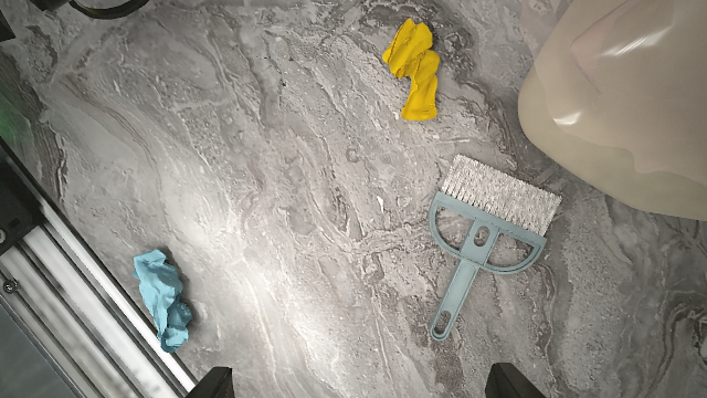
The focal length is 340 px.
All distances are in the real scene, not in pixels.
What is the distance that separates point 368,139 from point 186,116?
168 mm

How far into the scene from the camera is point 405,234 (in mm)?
314

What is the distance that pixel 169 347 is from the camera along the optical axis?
0.302m

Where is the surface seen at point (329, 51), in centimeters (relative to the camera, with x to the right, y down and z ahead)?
(-2.1, -13.3, 31.0)

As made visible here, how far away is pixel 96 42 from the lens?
0.314m

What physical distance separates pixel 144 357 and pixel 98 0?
330 millimetres

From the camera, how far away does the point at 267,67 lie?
0.312 m

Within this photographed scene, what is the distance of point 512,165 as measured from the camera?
1.019 feet

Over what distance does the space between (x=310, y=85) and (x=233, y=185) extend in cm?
11.5

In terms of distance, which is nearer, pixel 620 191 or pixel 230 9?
pixel 620 191

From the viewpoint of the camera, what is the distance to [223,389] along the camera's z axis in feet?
0.277

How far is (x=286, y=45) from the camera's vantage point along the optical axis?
0.311 m

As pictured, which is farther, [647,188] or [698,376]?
[698,376]

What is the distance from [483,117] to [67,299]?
16.57 inches

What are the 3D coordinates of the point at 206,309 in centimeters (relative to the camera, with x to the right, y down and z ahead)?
(-13.7, 10.2, 32.1)

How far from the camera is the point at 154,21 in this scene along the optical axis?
31.2 centimetres

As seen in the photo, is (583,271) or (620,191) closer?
(620,191)
